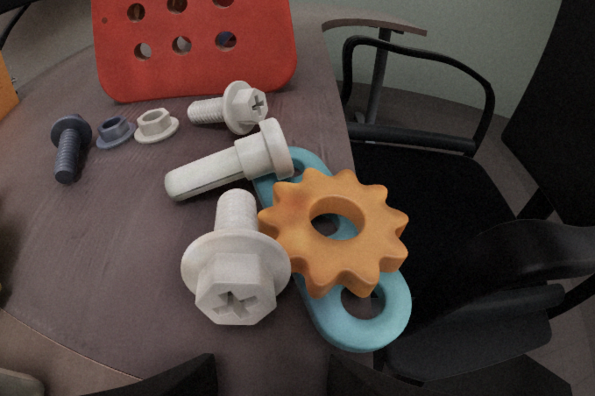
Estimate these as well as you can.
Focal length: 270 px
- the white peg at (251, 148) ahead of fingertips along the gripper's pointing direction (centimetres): 4.3
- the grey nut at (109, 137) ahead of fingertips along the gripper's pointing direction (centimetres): 9.2
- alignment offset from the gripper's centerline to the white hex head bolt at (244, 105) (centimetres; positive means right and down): (-1.5, -9.9)
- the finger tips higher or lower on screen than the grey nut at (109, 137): lower
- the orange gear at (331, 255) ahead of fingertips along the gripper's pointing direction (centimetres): 1.4
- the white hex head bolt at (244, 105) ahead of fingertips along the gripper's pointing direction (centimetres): 7.5
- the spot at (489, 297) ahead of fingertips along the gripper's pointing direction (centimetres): 19.7
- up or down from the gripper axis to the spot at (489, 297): down
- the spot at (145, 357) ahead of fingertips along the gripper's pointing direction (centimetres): 0.5
